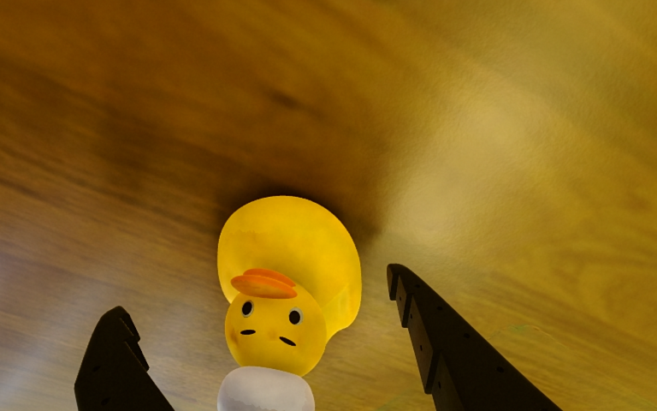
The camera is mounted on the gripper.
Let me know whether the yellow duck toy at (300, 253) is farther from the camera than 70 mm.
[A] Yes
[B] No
A
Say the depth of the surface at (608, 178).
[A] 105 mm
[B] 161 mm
A
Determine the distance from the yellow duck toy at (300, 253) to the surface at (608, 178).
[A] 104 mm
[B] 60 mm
A
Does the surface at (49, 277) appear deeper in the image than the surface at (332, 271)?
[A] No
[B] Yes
B
